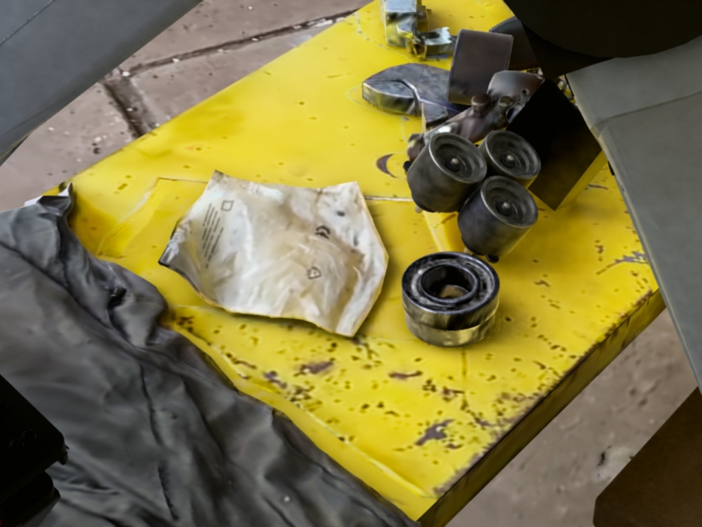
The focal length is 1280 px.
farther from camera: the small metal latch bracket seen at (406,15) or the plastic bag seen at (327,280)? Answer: The small metal latch bracket is deeper.
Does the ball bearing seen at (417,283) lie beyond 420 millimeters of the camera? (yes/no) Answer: yes
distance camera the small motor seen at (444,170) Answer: That's 718 millimeters.
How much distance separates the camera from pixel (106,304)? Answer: 733 millimeters or so.
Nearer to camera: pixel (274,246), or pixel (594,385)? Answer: Pixel (274,246), by the look of it.
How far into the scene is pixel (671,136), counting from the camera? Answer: 325 millimeters from the camera.
